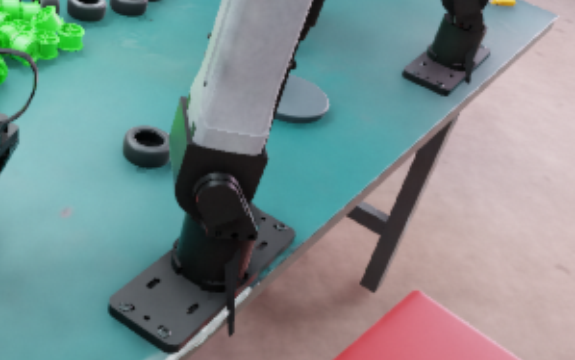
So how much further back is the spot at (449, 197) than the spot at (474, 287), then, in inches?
Approximately 11.8 inches.
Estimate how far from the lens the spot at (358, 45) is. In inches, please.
Approximately 45.5 inches.
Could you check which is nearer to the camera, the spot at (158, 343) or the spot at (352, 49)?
The spot at (158, 343).
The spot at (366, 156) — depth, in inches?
Approximately 35.9 inches.
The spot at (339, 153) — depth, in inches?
Approximately 35.5 inches.
